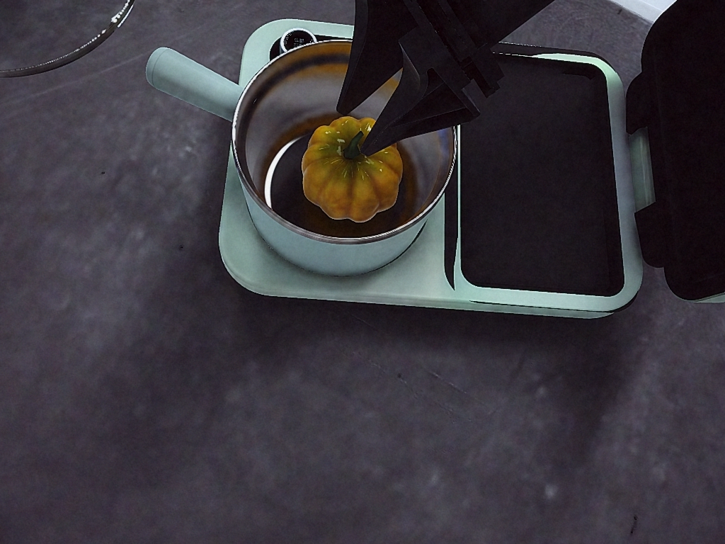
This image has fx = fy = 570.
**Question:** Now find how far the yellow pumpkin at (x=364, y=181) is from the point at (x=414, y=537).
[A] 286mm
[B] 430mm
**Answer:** [A] 286mm

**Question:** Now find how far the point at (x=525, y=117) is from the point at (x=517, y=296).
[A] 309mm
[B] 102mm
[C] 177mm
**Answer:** [C] 177mm

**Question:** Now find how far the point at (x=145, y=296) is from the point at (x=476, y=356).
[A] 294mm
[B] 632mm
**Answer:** [A] 294mm

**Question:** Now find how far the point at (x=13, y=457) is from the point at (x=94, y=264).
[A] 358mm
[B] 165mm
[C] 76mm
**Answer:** [B] 165mm

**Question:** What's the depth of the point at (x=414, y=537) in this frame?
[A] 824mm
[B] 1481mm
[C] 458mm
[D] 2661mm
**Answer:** [C] 458mm

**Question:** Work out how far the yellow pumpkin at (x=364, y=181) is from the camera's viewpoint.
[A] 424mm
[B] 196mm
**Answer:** [A] 424mm

